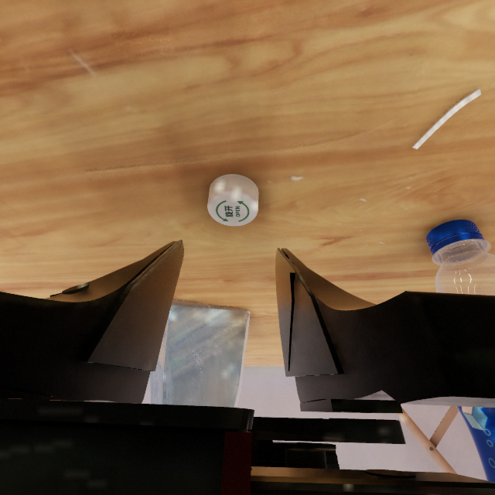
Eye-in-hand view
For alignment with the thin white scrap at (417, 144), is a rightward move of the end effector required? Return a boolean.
true
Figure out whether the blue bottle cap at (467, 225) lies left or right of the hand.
It's right for the blue bottle cap at (467, 225).
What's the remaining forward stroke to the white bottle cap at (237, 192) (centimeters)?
The white bottle cap at (237, 192): 2.4 centimetres.
